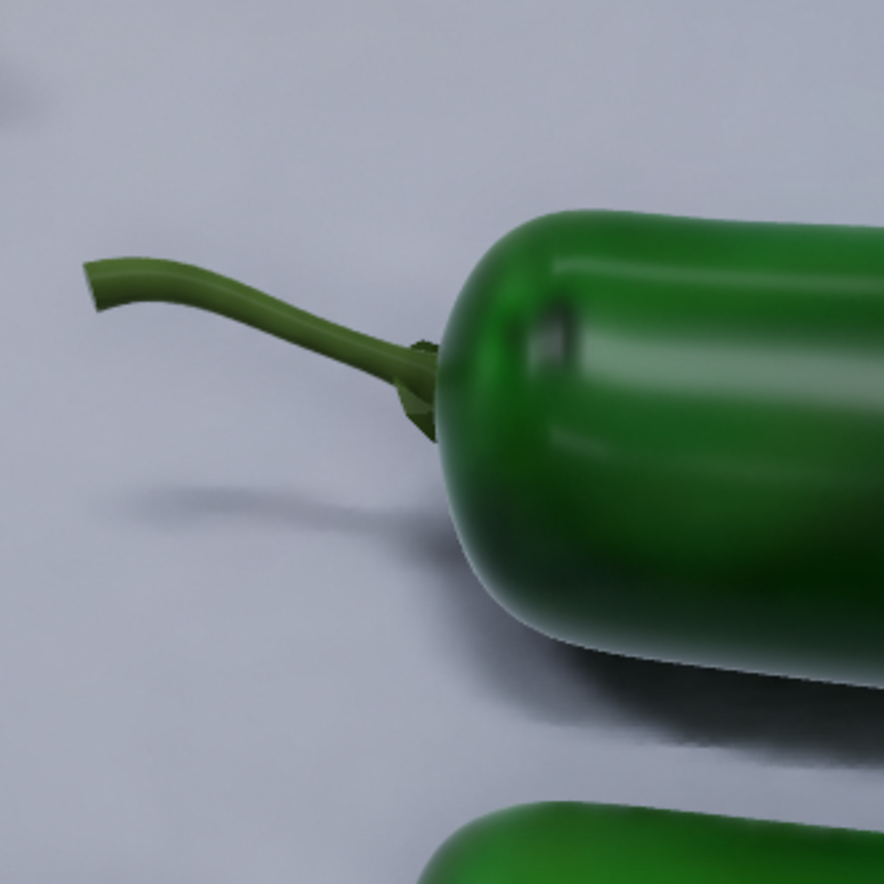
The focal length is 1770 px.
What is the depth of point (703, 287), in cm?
15.7
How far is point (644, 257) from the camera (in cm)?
16.0
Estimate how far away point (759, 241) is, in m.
0.16
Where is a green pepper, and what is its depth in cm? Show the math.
Position in the image: (834, 404)
Edge pixels: (686, 664), (723, 219)
Span in the image = √((723 − 686)² + (664 − 219)²) = 447 px
Real span ≈ 4.1 cm
Depth = focal length × real span ÷ span in the image = 1770 × 4.1 ÷ 447 = 16.2 cm
